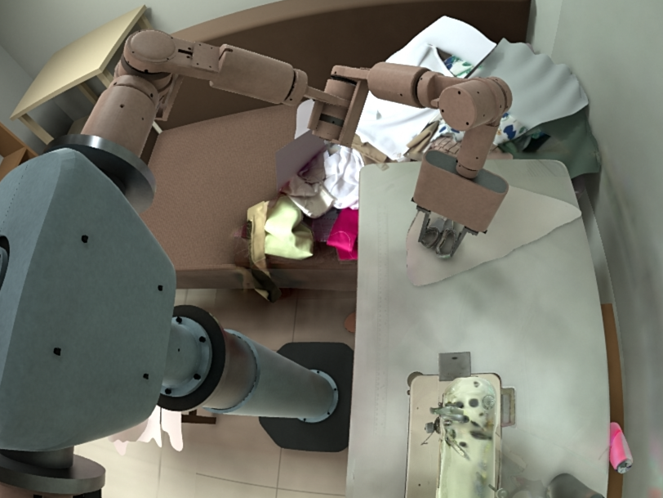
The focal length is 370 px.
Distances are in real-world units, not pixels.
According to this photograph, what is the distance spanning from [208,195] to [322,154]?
54.1 cm

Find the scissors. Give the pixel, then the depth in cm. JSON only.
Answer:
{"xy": [442, 227], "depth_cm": 78.8}

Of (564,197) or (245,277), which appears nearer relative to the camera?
(564,197)

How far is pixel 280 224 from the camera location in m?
1.22

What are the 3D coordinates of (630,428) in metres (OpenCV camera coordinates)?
(0.821, 0.462, 0.685)

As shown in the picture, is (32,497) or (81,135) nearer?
(32,497)

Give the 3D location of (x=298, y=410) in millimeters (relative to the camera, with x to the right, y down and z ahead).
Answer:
(-91, 461, 989)

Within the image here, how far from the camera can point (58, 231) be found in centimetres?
25.4

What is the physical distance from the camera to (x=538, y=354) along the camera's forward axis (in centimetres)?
64.0

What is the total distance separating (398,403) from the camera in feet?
2.16

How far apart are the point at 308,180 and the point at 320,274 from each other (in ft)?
1.12

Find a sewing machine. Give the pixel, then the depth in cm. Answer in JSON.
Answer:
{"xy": [459, 477], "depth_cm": 39.8}

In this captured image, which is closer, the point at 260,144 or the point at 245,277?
the point at 245,277

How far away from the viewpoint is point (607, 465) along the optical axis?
19.78 inches

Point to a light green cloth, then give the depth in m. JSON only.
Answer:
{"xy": [287, 231], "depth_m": 1.199}

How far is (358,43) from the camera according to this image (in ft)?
4.50

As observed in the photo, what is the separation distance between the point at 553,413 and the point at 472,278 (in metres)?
0.33

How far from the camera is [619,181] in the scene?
81.2 centimetres

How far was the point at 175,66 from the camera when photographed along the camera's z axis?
1.511 feet

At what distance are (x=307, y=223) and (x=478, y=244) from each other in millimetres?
710

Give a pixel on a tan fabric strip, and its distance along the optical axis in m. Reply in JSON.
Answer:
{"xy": [255, 240], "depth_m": 1.314}
